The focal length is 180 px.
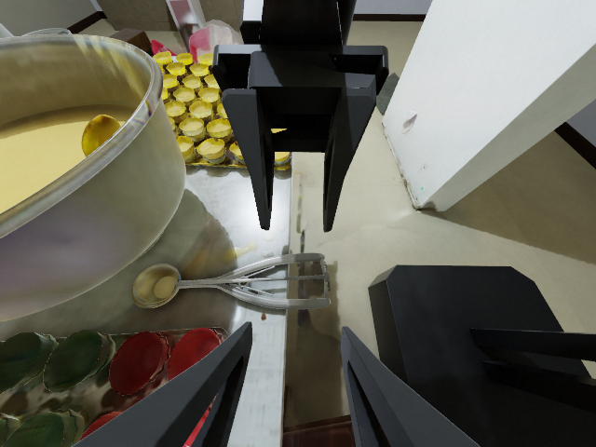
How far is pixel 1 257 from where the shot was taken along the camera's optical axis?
8.6 cm

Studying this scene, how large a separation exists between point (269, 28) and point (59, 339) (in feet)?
1.02

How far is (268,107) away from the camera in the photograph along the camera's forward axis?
11.0 centimetres

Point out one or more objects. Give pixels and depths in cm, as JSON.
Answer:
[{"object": "red baking cup", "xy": [141, 346], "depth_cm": 16.6}, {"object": "silver metal batter scoop", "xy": [160, 277], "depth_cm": 20.4}]

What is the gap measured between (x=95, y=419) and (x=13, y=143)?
285mm

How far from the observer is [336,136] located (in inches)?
3.90

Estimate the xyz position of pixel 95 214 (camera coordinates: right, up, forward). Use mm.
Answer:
(-124, 5, 109)

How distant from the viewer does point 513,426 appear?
528 millimetres

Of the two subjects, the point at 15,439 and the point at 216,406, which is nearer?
the point at 216,406

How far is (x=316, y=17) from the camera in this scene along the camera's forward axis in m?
0.09

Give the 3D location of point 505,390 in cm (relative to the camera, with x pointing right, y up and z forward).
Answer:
(65.6, -52.9, 56.6)

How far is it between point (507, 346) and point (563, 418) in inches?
11.20

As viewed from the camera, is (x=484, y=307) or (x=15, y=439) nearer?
(x=15, y=439)

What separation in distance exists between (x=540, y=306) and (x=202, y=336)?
115.8 cm

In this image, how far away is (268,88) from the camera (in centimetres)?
9.6

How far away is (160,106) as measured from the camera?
145 millimetres

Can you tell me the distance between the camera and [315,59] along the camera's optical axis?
99 mm

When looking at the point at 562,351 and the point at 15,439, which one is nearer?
the point at 15,439
